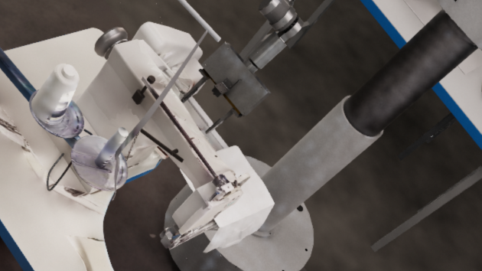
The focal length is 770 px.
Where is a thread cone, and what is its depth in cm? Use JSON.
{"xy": [49, 111], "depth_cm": 146.9}
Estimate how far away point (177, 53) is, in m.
2.00
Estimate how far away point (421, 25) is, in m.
3.01
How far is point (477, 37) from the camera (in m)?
1.91
